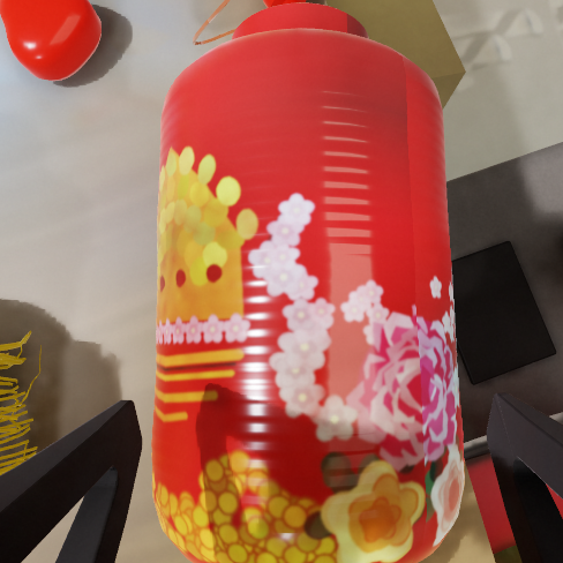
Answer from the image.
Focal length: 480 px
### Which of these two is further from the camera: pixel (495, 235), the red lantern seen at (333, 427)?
pixel (495, 235)

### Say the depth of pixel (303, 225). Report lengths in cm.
approximately 13.2 centimetres

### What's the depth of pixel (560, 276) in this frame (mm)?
approximately 775 millimetres

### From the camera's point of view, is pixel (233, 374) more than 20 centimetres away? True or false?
false

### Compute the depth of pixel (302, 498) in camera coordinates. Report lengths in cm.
approximately 12.3 centimetres

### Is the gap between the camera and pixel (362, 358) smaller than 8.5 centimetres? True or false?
false

